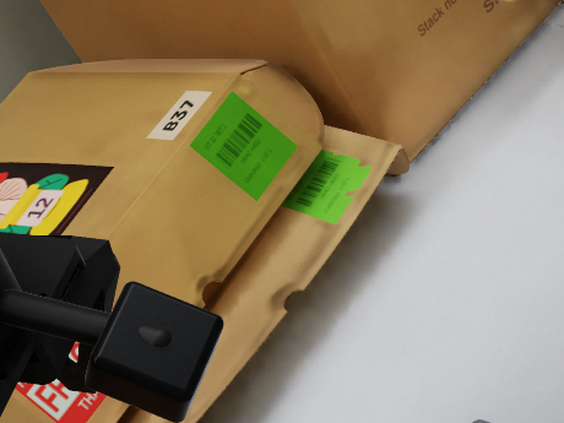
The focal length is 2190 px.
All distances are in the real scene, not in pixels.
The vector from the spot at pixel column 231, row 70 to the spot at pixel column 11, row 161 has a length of 0.15 m.
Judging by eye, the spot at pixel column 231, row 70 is 1.39 m from the camera.
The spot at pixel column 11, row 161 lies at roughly 1.41 m from the camera.
